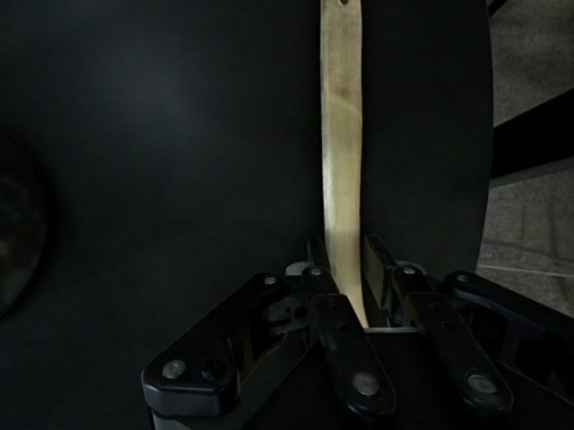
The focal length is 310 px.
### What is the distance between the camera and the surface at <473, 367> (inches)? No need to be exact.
3

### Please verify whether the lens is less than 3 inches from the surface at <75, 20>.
no

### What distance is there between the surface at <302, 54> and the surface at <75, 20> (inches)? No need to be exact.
5

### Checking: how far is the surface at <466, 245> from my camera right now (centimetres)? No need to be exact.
19

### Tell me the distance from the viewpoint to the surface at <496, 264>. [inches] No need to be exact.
11

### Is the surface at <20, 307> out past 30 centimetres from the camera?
no

